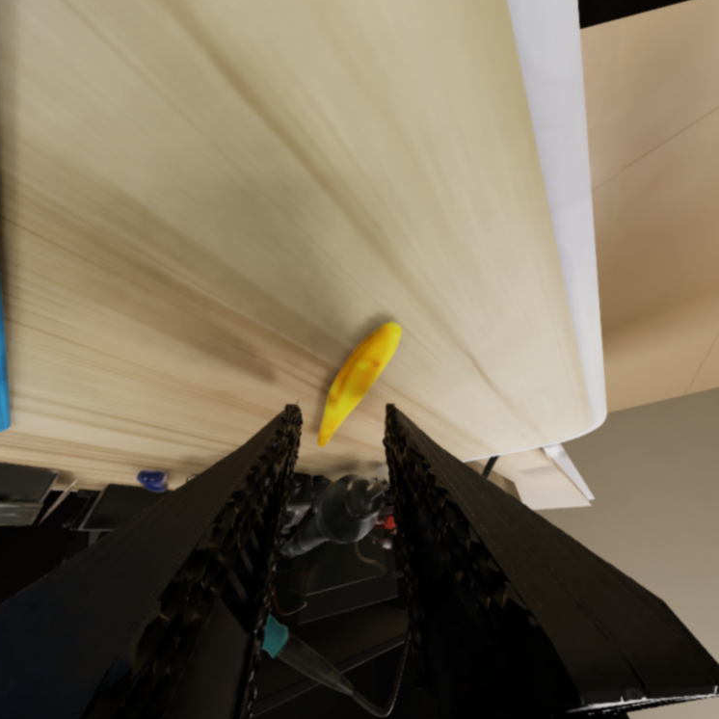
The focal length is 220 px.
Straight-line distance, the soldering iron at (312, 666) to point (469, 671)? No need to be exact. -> 12in
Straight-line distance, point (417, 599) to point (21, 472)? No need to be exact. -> 14in
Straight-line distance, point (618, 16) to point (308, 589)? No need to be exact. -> 36in
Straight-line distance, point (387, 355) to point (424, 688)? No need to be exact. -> 4in
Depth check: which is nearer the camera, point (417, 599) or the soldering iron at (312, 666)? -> point (417, 599)
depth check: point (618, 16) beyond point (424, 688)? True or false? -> true
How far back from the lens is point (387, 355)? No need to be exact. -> 3in
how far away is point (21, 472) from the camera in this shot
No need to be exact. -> 8in
